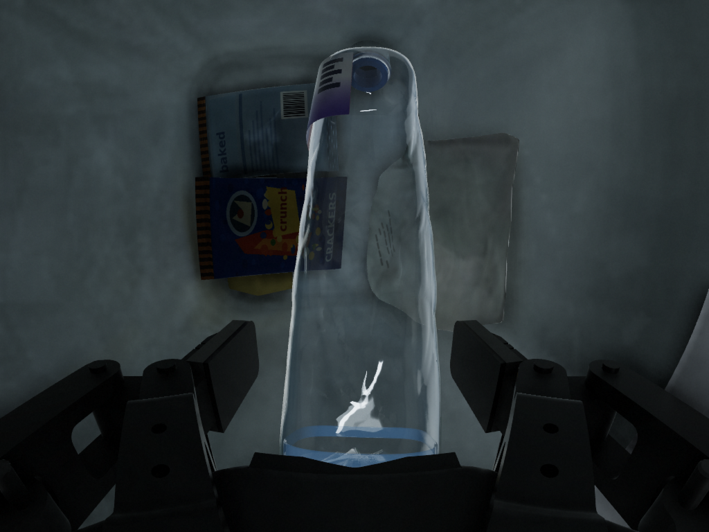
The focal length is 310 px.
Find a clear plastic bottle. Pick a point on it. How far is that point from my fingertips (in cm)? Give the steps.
Where the fingertips would meet: at (354, 347), depth ≈ 10.5 cm
Clear plastic bottle: at (363, 138), depth ≈ 12.3 cm
Ahead = object depth − fingertip depth = 12.3 − 10.5 = 1.8 cm
Right of the fingertips ≈ 0.4 cm
Down from the fingertips ≈ -8.3 cm
Total distance = √(ahead² + right² + down²) = √(1.8² + 0.4² + (-8.3)²) = 8.5 cm
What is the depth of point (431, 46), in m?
0.145
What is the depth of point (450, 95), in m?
0.145
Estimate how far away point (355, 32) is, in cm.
15.5
